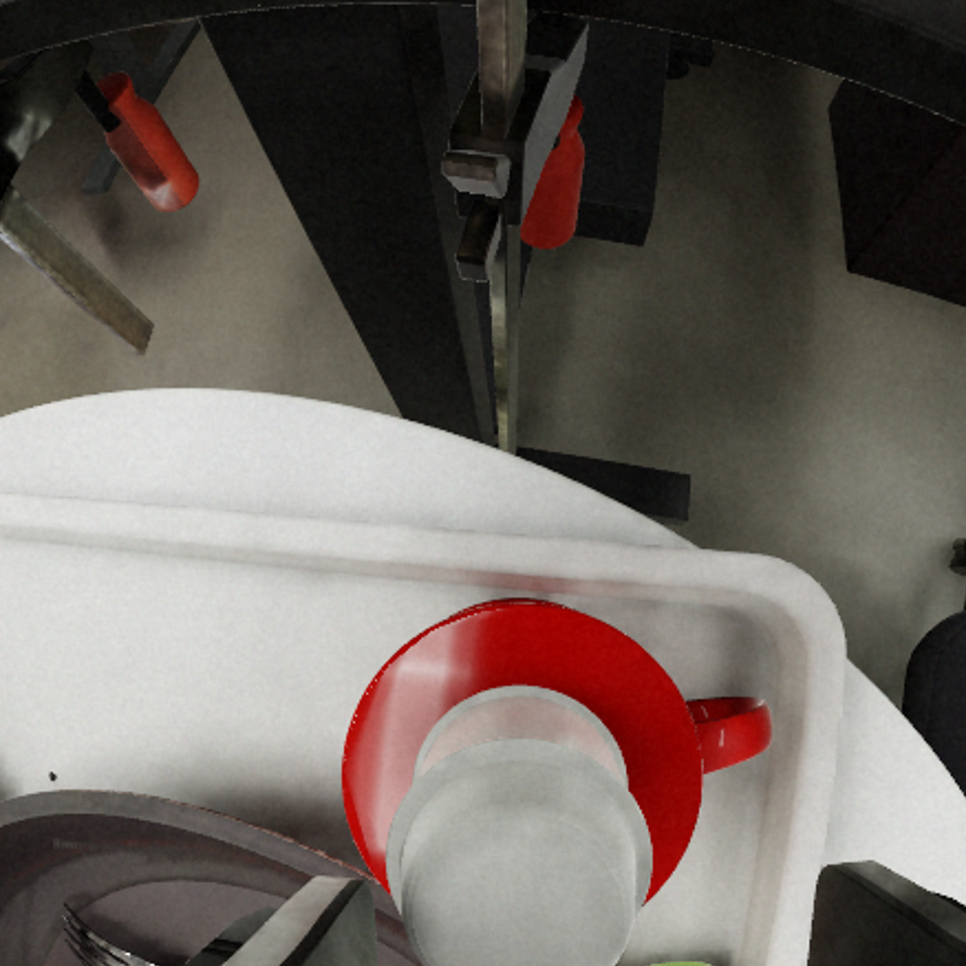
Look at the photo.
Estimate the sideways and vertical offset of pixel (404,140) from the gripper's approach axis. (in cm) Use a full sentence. To center pixel (404,140) on the tool axis, the gripper moves 6.4 centimeters to the left and 25.1 centimeters up.
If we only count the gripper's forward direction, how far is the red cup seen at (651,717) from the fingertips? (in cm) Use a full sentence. Along the tool axis, the red cup seen at (651,717) sits beyond the tool tip by 6.2 centimeters.
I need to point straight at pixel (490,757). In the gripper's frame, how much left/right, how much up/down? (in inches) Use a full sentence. The alignment correction needed for pixel (490,757) in gripper coordinates is 0.5 inches to the left and 1.0 inches up.
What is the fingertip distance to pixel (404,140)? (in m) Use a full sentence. The separation between the fingertips and pixel (404,140) measures 0.292 meters.
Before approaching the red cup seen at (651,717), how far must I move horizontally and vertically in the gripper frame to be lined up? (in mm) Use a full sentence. In the gripper frame, pointing the fingers straight at the red cup seen at (651,717) calls for a shift of 18 millimeters to the right and 24 millimeters up.
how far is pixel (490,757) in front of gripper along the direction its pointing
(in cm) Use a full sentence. The along-axis distance from the fingertips to pixel (490,757) works out to 0.9 centimeters.
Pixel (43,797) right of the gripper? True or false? false
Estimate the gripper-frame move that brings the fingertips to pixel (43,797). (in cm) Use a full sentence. Measured from the fingertips in gripper coordinates, pixel (43,797) lies 15.7 centimeters to the left, 1.2 centimeters down and 8.0 centimeters forward.
